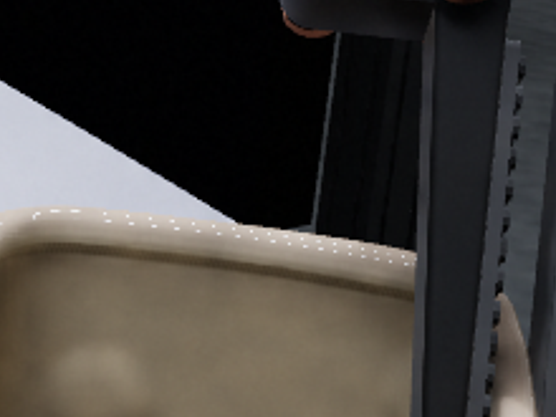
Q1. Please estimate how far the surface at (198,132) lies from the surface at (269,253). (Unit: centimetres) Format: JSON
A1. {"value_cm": 170.1}

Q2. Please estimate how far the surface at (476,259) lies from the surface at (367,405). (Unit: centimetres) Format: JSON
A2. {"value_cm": 5.6}

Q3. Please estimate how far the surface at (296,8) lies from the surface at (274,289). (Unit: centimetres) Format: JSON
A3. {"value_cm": 4.8}

